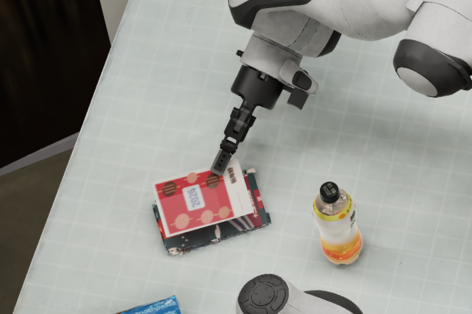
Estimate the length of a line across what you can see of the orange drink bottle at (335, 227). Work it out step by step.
True size ≈ 5.7 cm
Edge pixels: (319, 231), (355, 223)
Apparent size = √((355 − 319)² + (231 − 223)²) = 37 px
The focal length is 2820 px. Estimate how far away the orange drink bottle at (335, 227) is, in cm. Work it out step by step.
Distance = focal length × true size ÷ apparent size = 2820 × 5.7 ÷ 37 = 434.4 cm
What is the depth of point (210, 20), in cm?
467.2
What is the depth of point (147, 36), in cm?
466.8
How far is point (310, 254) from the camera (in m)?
4.442
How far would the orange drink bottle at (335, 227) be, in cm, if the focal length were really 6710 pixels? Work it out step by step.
Distance = focal length × true size ÷ apparent size = 6710 × 5.7 ÷ 37 = 1033.7 cm
